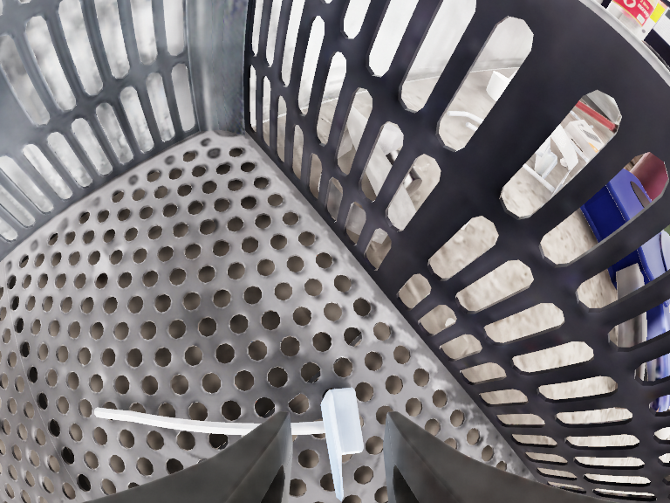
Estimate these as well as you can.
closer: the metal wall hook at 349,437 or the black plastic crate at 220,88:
metal wall hook
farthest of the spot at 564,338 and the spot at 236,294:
spot at 236,294
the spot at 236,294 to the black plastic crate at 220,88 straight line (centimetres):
11.4
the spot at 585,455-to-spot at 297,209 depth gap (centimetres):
8.5
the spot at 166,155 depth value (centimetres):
15.6
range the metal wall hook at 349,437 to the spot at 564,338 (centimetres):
8.2
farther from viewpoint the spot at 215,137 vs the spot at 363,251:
spot at 215,137
